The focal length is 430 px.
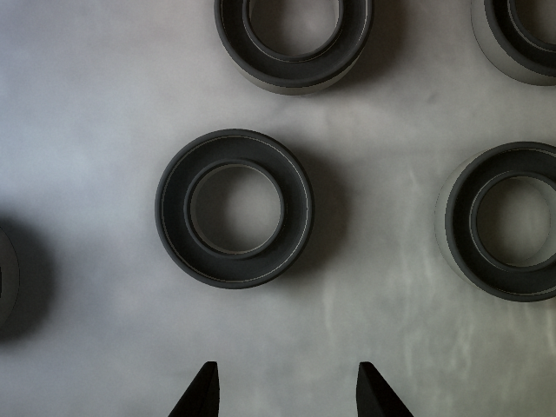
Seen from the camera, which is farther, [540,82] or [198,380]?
[540,82]

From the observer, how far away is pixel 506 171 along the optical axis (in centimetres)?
19.9

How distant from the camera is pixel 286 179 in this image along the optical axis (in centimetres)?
20.0

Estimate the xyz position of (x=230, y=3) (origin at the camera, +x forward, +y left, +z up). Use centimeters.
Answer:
(20.0, 2.2, 9.6)

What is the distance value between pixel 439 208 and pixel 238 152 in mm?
99

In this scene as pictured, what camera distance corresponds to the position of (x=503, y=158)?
7.86 inches

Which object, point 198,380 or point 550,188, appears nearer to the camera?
point 198,380

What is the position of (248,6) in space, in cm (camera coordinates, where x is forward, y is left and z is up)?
(19.7, 1.4, 9.4)

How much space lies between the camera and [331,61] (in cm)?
20.0

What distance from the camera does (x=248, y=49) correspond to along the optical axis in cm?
20.0

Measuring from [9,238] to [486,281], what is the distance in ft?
0.757

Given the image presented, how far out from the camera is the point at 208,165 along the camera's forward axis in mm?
197

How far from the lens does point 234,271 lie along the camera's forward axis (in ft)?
0.655

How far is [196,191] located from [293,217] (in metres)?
0.048

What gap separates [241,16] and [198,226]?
0.102 m

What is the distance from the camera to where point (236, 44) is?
7.87 inches

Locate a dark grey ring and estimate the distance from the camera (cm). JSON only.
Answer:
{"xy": [453, 208], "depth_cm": 19.3}
